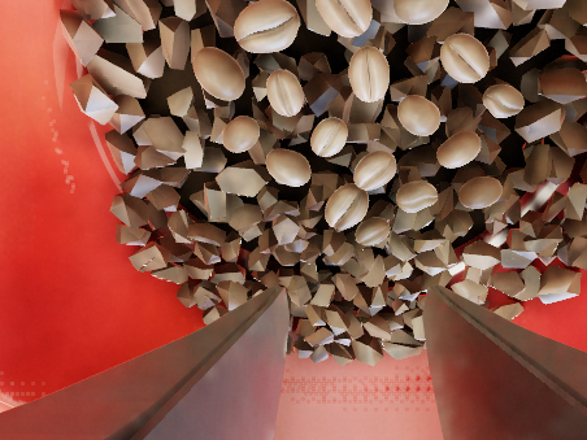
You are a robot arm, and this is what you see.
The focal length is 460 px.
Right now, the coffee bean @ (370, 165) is 1.2 in from the gripper tips.
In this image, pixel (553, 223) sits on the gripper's right.
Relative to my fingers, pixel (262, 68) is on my left.
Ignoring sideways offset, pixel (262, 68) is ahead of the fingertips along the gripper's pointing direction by 0.8 in.
